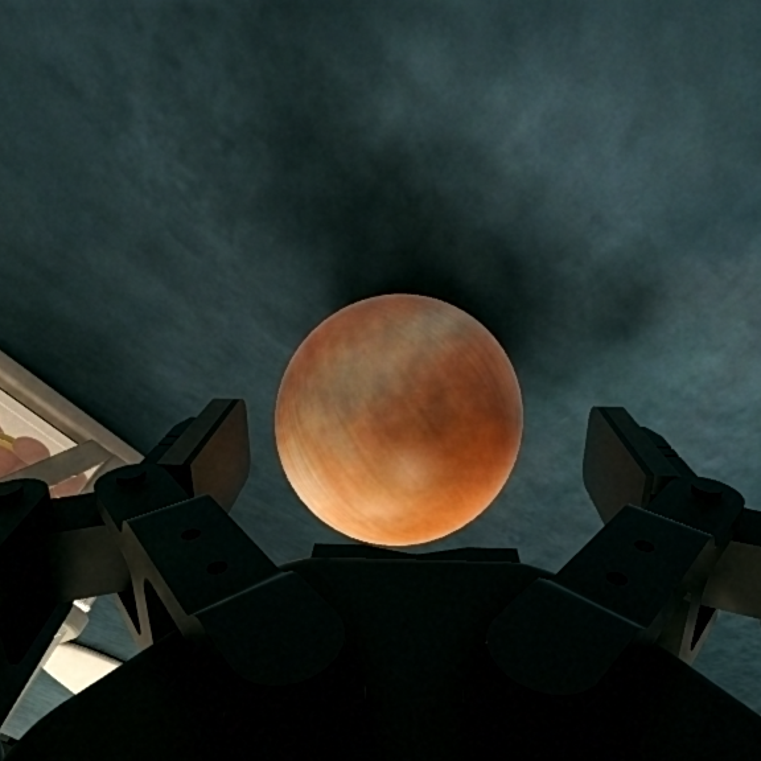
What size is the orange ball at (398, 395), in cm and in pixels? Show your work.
Real span ≈ 5.7 cm
Edge pixels: (398, 294), (398, 545)
Span in the image = 545 - 294 = 251 px
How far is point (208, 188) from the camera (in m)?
0.159
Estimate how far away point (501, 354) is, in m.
0.139
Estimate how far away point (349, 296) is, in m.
0.171
